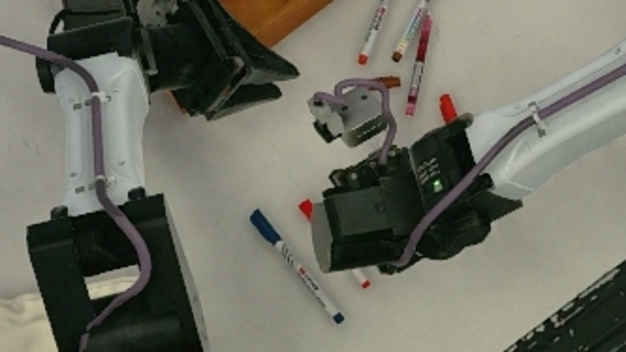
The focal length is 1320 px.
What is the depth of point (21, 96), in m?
1.363
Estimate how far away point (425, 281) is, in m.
1.274
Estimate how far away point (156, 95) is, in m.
1.362
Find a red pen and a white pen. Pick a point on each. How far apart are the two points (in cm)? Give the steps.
Red pen: pixel (423, 34), depth ≈ 137.7 cm
White pen: pixel (309, 285), depth ≈ 126.3 cm
Gap across the image ≈ 27.0 cm
Depth gap = 137.7 − 126.3 = 11.4 cm
Distance = √(gap across the image² + depth gap²) = √(27.0² + 11.4²) = 29.3 cm
